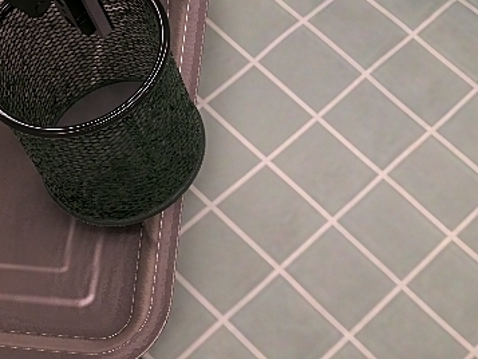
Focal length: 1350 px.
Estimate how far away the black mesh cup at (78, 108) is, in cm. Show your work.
Actual size ≈ 8.1 cm
Edges: (16, 135), (177, 66)
Size in pixels = sqrt((177 - 16)^2 + (135 - 66)^2) = 175 px
Distance from the camera = focal length * actual size / size in pixels = 1350 * 8.1 / 175 = 62.5 cm
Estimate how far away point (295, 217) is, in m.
0.69
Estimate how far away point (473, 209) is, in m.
0.70
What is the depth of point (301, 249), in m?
0.68
